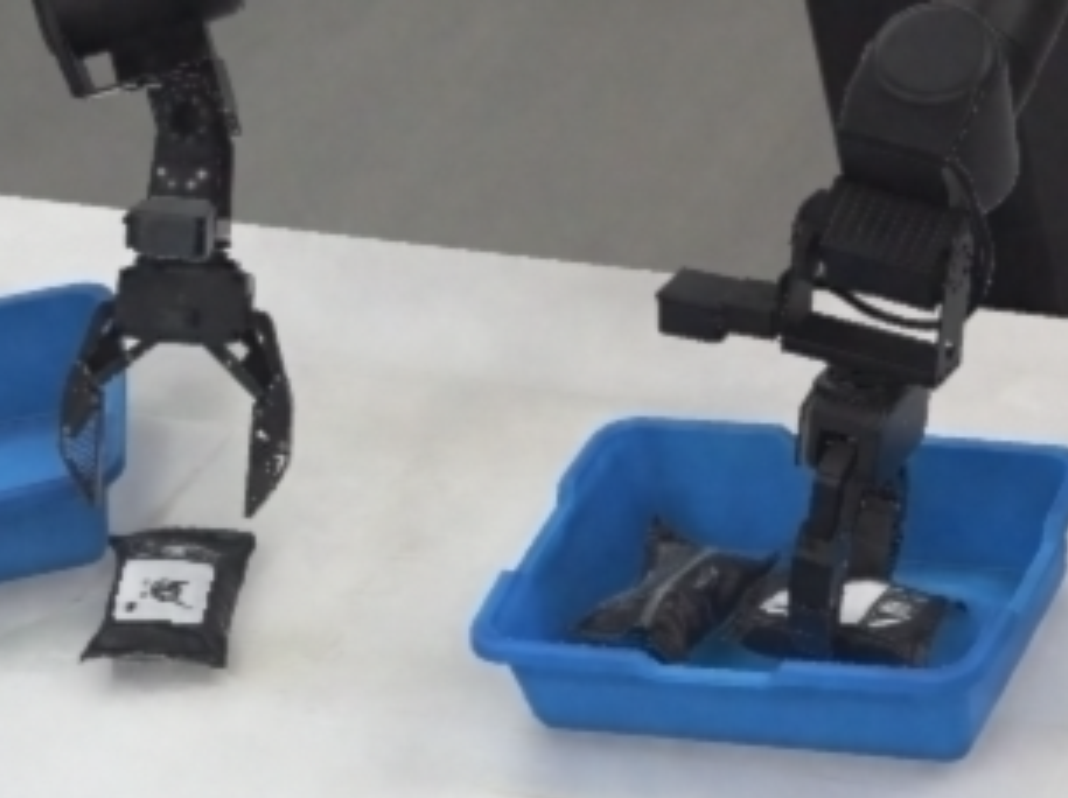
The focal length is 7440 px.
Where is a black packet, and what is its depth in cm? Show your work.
Pixel: (166, 621)
Edge pixels: (112, 586), (234, 614)
Span in pixels = √((234 − 112)² + (614 − 586)²) = 125 px
True span ≈ 7.6 cm
Distance from the camera = focal length × true span ÷ span in pixels = 7440 × 7.6 ÷ 125 = 452.4 cm
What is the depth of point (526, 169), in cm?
640.1
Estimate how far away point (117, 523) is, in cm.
464.7
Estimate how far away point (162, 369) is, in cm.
478.7
